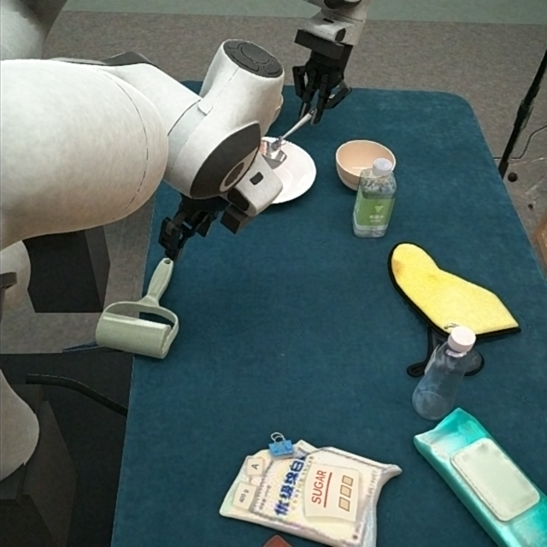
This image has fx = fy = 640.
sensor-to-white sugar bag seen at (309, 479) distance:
85.3 centimetres
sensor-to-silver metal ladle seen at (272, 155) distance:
126.3 centimetres
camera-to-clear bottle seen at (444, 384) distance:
88.7 centimetres
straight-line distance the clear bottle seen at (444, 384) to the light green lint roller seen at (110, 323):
49.7 centimetres
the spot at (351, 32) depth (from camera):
121.1 centimetres
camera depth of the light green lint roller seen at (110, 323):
97.7 centimetres
